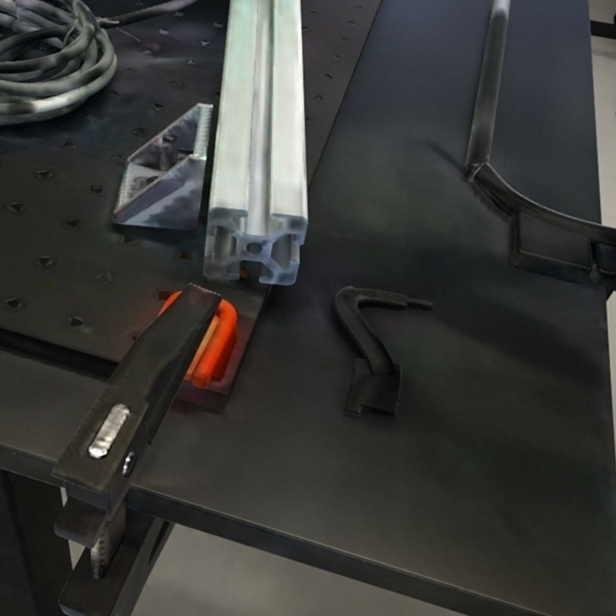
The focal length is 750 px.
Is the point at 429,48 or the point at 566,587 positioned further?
the point at 429,48

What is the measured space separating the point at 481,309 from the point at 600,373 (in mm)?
58

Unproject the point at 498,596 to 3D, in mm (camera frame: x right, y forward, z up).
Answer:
(64, 252, -97)

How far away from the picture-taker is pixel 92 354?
0.906 feet

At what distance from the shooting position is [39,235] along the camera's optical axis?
313mm

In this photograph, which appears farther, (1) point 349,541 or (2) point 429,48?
(2) point 429,48

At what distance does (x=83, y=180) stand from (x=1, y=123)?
54mm

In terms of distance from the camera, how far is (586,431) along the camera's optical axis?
1.005ft

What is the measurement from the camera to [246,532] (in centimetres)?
25.8

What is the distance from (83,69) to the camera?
0.365 metres

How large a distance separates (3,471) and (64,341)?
185 millimetres

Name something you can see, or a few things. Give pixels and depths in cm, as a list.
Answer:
- coiled gray cable [82,41]: 36.7 cm

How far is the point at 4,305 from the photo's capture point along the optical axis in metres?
0.285

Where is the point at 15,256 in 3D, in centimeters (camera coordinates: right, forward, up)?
(-11.8, 30.3, 2.1)

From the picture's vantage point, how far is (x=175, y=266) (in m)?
0.314

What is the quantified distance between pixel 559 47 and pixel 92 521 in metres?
0.478

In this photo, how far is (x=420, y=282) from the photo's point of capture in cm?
34.9
